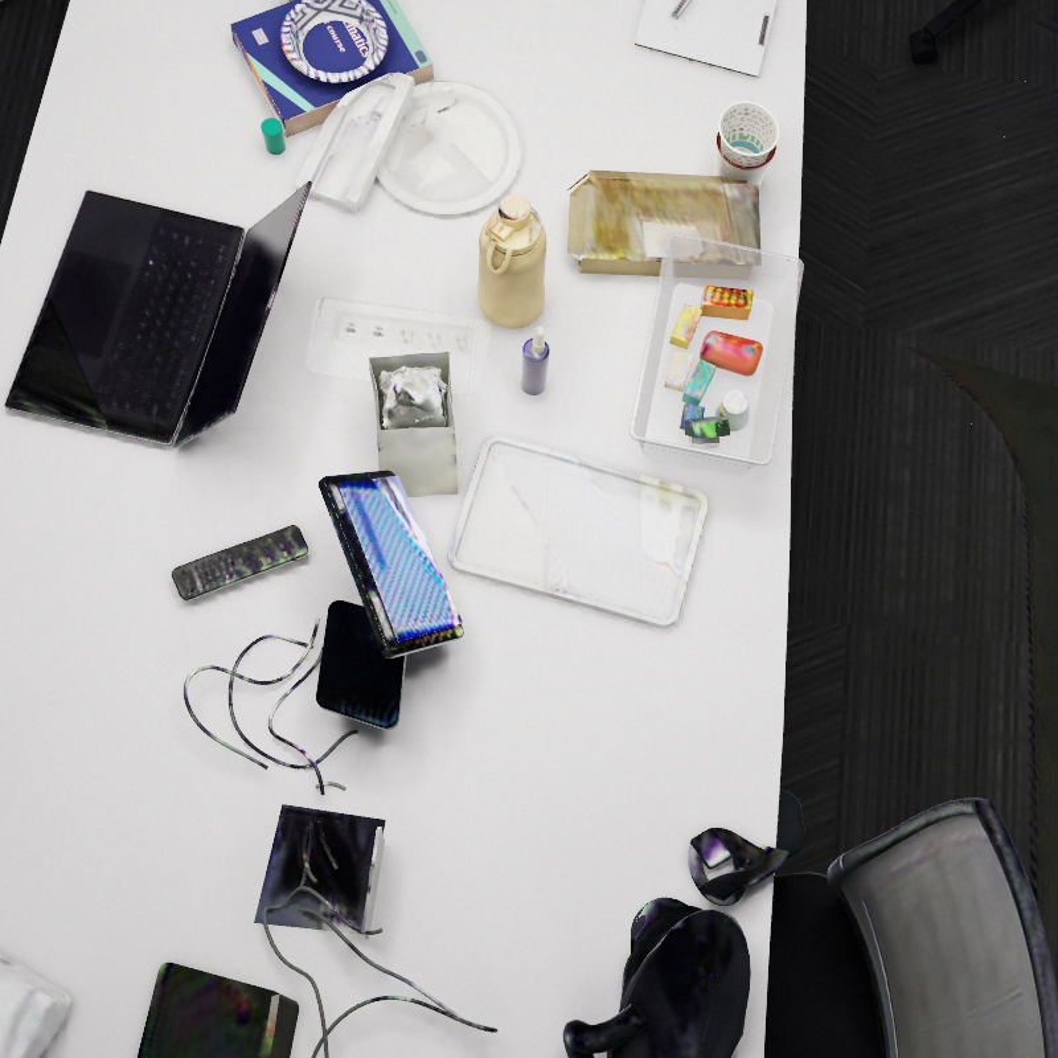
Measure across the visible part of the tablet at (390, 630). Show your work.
Real size ≈ 35.5 cm
Endpoints: (389, 729), (392, 472)
Size in pixels = sqrt((392 - 389)^2 + (729 - 472)^2) = 257 px
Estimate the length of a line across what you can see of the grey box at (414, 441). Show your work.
Real size ≈ 20.2 cm
Endpoints: (408, 354), (419, 496)
Size in pixels = sqrt((419 - 408)^2 + (496 - 354)^2) = 142 px
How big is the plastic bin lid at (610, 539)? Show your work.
Real size ≈ 33.2 cm
Endpoints: (464, 498), (694, 563)
Size in pixels = sqrt((694 - 464)^2 + (563 - 498)^2) = 239 px
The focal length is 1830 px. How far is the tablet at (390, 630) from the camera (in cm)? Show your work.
Depth = focal length * real size / size in pixels = 1830 * 35.5 / 257 = 252.8 cm
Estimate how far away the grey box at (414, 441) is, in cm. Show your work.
Depth = focal length * real size / size in pixels = 1830 * 20.2 / 142 = 260.3 cm
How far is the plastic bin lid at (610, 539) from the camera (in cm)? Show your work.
Depth = focal length * real size / size in pixels = 1830 * 33.2 / 239 = 254.2 cm
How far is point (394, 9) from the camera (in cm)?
273.7
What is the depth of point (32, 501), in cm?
246.1
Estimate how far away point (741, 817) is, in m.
2.476
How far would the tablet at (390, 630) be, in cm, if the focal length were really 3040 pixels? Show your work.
Depth = focal length * real size / size in pixels = 3040 * 35.5 / 257 = 419.9 cm
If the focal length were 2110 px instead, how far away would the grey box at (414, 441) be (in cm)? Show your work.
Depth = focal length * real size / size in pixels = 2110 * 20.2 / 142 = 300.2 cm
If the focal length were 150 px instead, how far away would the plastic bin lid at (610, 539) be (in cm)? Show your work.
Depth = focal length * real size / size in pixels = 150 * 33.2 / 239 = 20.8 cm
